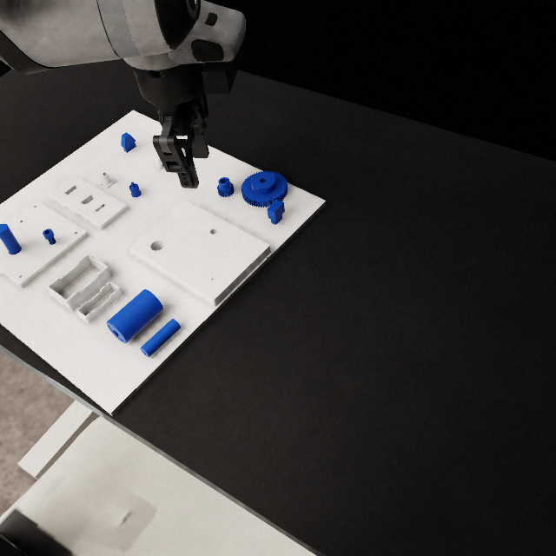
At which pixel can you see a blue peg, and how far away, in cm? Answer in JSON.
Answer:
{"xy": [7, 233], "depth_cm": 78.4}

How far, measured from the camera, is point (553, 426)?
60.7 centimetres

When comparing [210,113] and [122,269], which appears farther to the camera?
[210,113]

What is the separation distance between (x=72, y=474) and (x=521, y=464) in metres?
0.87

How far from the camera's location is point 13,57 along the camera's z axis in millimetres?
516

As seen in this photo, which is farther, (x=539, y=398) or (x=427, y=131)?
(x=427, y=131)

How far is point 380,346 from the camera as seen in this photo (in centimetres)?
68.4

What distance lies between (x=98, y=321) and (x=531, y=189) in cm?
57.1

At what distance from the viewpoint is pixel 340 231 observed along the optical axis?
79.9 centimetres

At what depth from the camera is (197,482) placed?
1136 millimetres

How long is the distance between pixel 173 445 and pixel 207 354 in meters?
0.11

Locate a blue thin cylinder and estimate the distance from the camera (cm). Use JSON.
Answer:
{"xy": [166, 334], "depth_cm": 69.9}

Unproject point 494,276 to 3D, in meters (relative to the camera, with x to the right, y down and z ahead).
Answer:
(0.253, -0.002, 0.729)

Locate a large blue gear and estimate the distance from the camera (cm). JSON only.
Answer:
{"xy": [267, 182], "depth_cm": 83.2}

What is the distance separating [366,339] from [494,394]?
0.14m

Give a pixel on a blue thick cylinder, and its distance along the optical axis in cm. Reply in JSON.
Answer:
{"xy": [150, 306], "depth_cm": 70.8}

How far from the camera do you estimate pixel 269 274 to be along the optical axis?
76.5 centimetres

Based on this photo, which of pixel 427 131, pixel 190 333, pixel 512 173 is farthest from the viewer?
pixel 427 131

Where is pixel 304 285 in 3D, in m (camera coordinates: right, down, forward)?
(0.032, 0.009, 0.748)

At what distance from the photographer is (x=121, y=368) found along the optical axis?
0.69 m

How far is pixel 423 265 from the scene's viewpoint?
750 mm

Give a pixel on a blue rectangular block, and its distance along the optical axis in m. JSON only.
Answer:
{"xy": [273, 213], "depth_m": 0.789}
